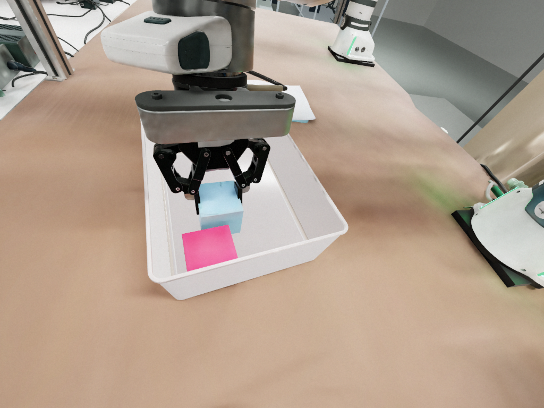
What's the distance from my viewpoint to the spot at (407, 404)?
Around 10.6 inches

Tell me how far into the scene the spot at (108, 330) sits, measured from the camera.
Around 10.3 inches

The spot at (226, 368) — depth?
Around 10.2 inches

